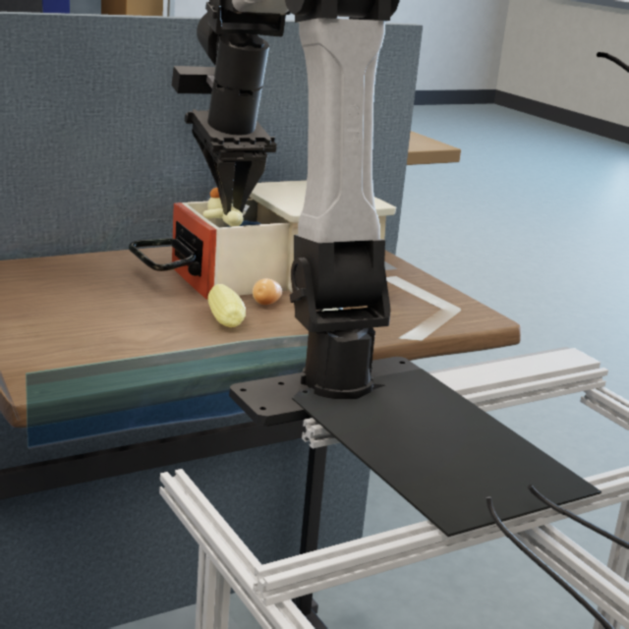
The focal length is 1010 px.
(1) Tell me how much more distant the spot at <124, 470> is than the orange vegetable near <260, 289>. Reply in plain English.
Solution: Something like 26.3 cm.
(2) The spot at <311, 382> to the yellow corn near <218, 303>, how far? Reply in plain English.
Solution: Estimated: 21.3 cm.
(3) How far back from the lens is the spot at <390, 472>? Reply in plain English.
Solution: It's 82.1 cm away.
(4) What margin of depth does the spot at <399, 285> have over the yellow corn near <218, 303>? Reply in plain English.
Solution: Around 18.7 cm, I think.
(5) Can you tell me whether the spot at <311, 382> or the spot at <486, 478> is closer to the camera? Reply in plain English.
Solution: The spot at <486, 478> is closer.
